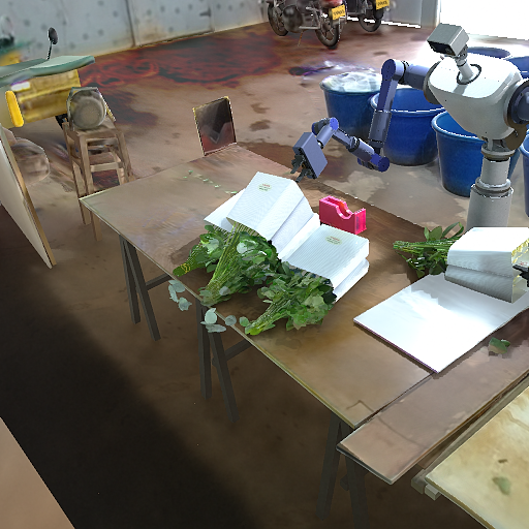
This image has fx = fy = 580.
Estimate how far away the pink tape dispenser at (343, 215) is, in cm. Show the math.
True size: about 20.4 cm
Opposite edges: (319, 206), (365, 224)
Apparent size = sqrt((365 - 319)^2 + (224 - 206)^2) = 49 px
Depth = focal length * true size / apparent size = 580 * 20.4 / 49 = 241.5 cm
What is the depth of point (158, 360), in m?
2.856
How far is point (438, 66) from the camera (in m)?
2.145
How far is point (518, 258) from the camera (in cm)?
181.5
